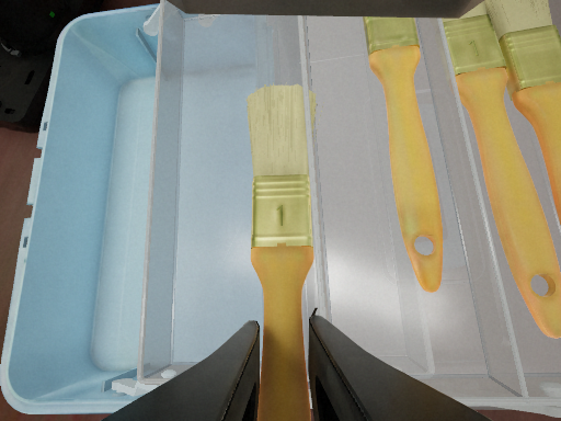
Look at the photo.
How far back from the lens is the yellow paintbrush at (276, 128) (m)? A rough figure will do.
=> approximately 0.12 m
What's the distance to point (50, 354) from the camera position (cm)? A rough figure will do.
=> approximately 20 cm
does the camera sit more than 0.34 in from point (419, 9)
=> yes
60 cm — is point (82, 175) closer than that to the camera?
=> yes
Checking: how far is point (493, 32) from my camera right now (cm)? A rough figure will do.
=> approximately 13 cm
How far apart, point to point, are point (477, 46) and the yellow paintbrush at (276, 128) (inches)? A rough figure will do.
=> approximately 4 in
